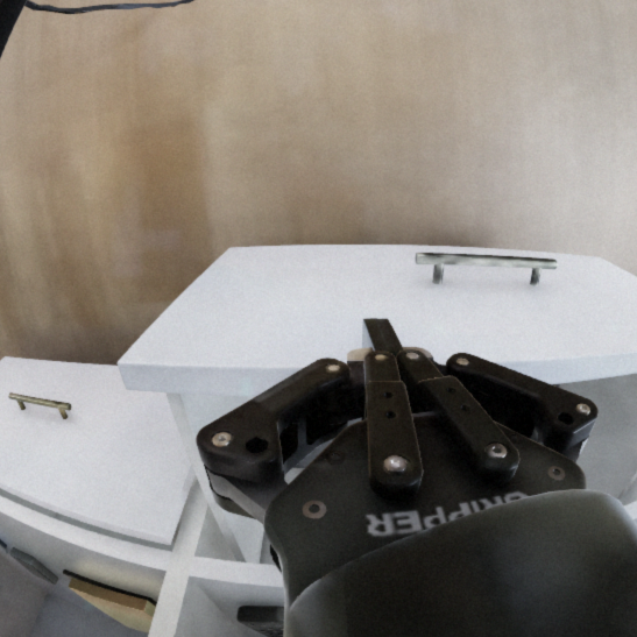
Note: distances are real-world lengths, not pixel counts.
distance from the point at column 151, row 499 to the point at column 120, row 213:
42 cm
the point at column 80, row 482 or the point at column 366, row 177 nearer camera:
the point at column 80, row 482
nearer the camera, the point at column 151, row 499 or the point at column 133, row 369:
the point at column 133, row 369
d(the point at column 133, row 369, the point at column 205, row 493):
15 cm
